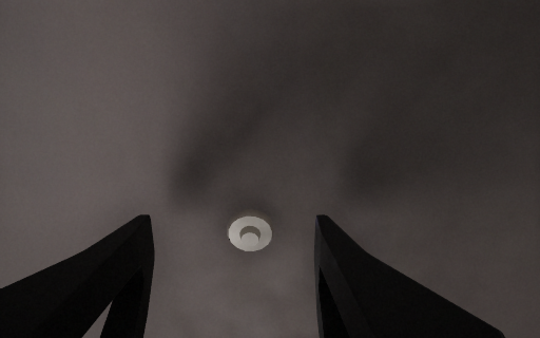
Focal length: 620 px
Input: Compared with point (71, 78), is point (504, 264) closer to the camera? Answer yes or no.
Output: no
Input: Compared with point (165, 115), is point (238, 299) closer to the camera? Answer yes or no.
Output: no
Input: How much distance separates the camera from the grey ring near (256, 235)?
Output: 6.7 inches
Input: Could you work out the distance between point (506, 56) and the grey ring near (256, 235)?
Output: 3.1 inches
